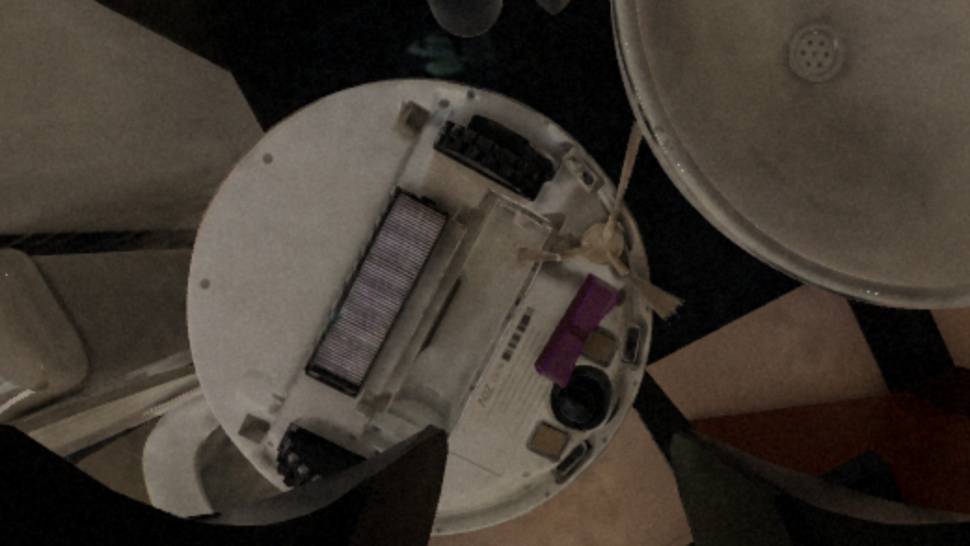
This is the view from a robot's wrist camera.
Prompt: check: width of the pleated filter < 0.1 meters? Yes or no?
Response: Yes.

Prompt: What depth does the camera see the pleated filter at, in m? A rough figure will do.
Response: 0.30 meters.

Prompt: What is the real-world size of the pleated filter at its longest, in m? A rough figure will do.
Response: 0.15 meters.

